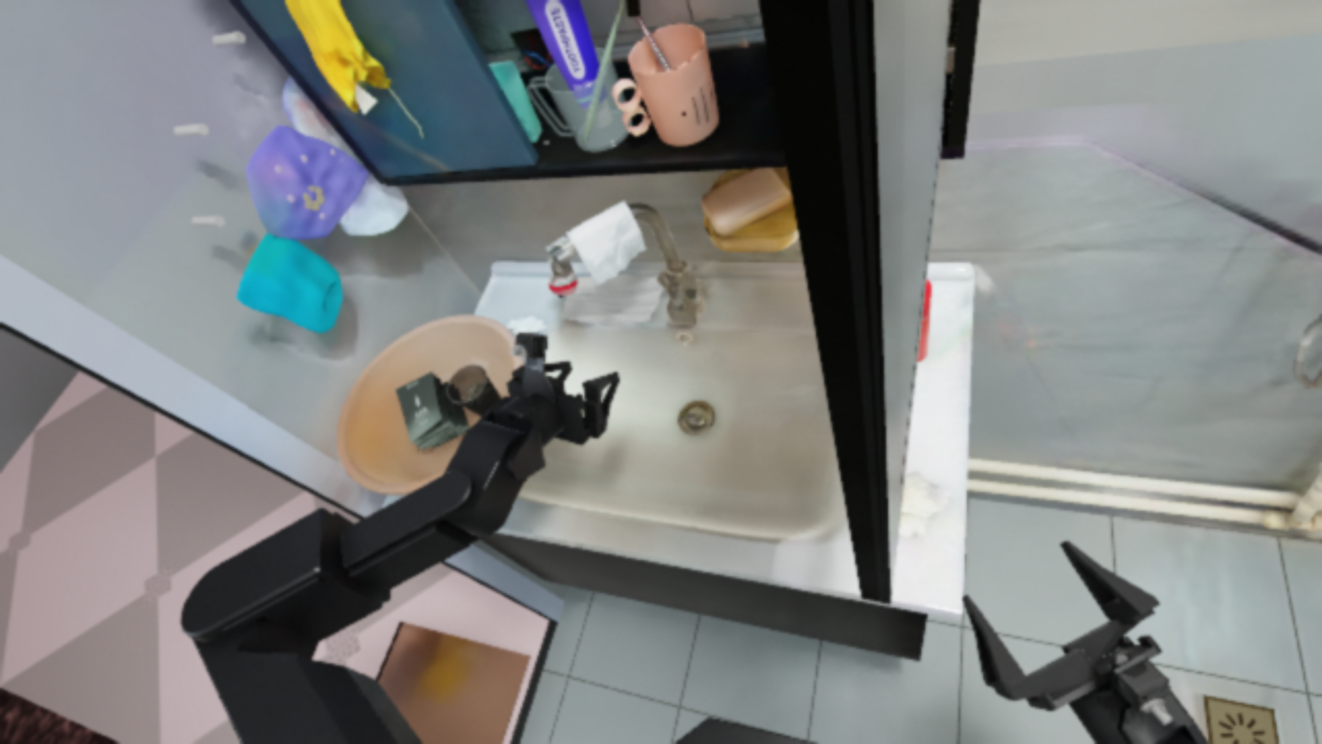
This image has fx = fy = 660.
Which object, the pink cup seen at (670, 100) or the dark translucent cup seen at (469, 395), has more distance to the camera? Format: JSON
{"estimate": "dark translucent cup"}
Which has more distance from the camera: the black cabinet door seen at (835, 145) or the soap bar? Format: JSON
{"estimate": "soap bar"}
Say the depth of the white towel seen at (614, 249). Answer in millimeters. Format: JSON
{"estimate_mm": 877}
